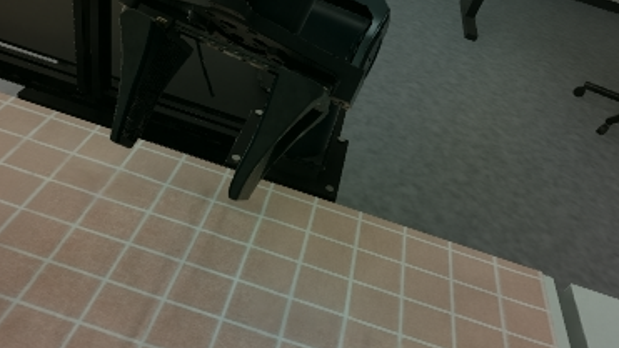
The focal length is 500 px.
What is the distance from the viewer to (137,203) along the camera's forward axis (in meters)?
0.443

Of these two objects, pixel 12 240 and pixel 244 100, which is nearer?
pixel 12 240

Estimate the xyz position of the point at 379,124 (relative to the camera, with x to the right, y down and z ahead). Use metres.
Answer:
(0.288, -0.207, 2.084)

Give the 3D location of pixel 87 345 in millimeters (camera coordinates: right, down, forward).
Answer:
(-154, 120, 337)

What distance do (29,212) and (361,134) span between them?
1660 millimetres

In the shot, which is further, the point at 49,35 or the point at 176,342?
the point at 49,35

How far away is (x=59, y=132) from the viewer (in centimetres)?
48.4

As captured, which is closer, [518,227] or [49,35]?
[49,35]

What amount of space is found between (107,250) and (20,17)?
1.536 feet

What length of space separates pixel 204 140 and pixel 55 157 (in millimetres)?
203

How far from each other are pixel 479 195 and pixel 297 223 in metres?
1.553

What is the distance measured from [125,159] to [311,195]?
18.9 centimetres

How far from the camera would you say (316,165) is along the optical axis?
20.29 inches

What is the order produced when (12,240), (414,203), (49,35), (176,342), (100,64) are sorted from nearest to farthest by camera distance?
(176,342), (12,240), (100,64), (49,35), (414,203)

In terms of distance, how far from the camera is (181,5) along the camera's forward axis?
0.270 meters

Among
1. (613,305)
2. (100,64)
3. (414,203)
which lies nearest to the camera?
(613,305)

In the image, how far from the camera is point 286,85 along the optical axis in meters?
0.247

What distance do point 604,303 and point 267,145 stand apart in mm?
445

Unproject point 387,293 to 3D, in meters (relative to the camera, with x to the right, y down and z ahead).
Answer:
(0.069, 0.106, 0.444)

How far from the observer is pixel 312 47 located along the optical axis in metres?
0.258

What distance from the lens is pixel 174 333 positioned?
361 mm

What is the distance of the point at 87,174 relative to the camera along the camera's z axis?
453 millimetres

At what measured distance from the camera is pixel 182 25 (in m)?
0.279
